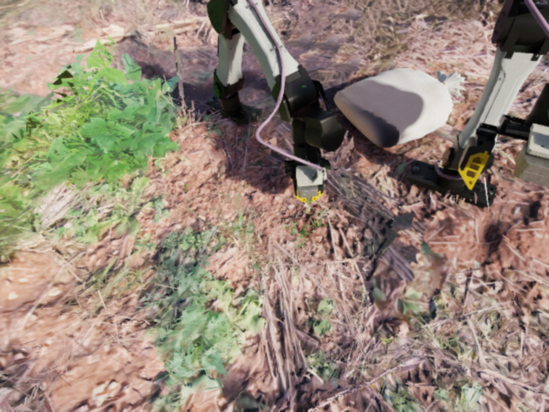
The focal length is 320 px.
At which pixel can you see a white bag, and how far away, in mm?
[414,107], 896 mm

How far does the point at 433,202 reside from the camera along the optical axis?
797 millimetres

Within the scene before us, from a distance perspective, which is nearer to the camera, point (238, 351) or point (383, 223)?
point (238, 351)

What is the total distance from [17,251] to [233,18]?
0.756 m

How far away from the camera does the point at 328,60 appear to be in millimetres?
1225

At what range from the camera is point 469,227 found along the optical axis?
76.8 centimetres

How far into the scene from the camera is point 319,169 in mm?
638

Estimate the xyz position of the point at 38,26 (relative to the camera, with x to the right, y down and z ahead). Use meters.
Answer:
(-1.200, -0.913, 1.618)

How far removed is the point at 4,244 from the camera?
74.7cm

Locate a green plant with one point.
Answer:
[173,361]

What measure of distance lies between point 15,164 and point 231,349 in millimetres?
767

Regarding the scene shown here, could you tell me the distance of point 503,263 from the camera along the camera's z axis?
705 millimetres

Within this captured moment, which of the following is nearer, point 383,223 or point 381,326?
point 381,326

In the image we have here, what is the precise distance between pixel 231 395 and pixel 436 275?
0.504 metres

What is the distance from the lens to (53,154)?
0.816 meters

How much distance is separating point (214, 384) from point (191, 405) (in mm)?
61

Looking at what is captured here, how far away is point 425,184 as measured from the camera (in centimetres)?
81.0

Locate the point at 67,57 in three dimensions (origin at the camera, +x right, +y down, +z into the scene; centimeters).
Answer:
(-91.1, -65.0, 140.0)

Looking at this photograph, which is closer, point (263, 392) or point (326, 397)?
point (326, 397)
